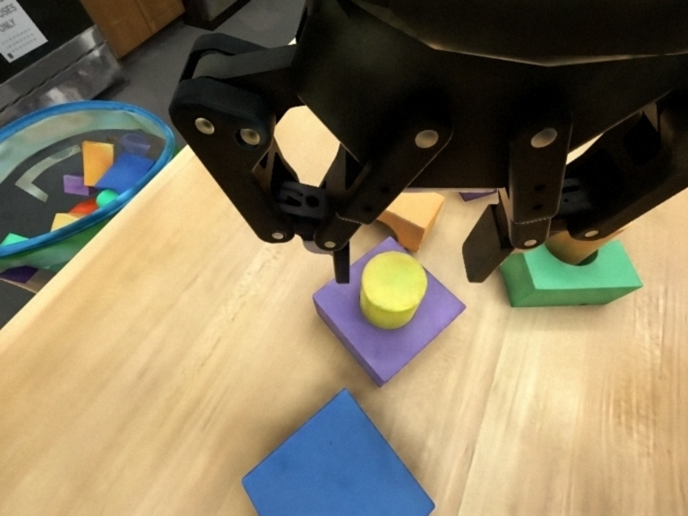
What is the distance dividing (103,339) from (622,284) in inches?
15.14

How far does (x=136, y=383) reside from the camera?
0.231 m

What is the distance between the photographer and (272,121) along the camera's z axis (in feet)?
0.247

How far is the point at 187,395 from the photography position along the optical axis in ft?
0.744

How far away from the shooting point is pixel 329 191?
11.0 centimetres

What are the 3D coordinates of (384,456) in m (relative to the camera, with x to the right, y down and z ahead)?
(0.023, 0.110, 0.174)

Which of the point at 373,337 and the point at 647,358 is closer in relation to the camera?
the point at 373,337

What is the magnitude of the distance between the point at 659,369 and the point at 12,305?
6.454 feet

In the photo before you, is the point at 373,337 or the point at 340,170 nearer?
the point at 340,170

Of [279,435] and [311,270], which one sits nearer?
[279,435]

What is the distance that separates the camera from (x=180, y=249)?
28.4cm

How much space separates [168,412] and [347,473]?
0.442ft

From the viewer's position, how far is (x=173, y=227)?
0.970ft

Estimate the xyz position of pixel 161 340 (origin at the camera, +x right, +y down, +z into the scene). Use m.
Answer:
(-0.142, 0.064, 0.246)

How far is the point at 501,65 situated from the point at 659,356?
0.936 feet

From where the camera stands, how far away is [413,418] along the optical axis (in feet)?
0.710

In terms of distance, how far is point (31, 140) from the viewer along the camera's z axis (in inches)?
18.53

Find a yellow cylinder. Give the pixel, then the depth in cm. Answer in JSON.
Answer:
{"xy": [391, 302], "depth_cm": 17.7}
